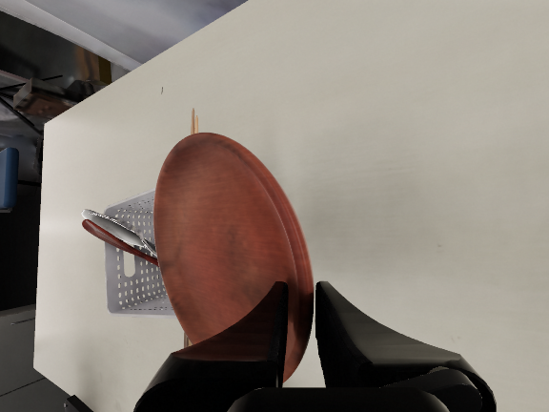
viewer distance to the white basket at (151, 308) - 32.1 cm
closer one (the spot at pixel (393, 195), the spot at pixel (178, 77)) - The spot at pixel (393, 195)
the reddish-brown utensil at (113, 238) depth beyond the spot at pixel (260, 210) - 22.6 cm
z offset the spot at pixel (55, 134) from the spot at pixel (314, 175) - 44.6 cm
the spot at pixel (306, 272) observed depth - 9.8 cm
camera depth of the spot at pixel (78, 194) - 62.9 cm
true distance the reddish-brown utensil at (113, 238) to the white basket at (151, 308) - 10.9 cm
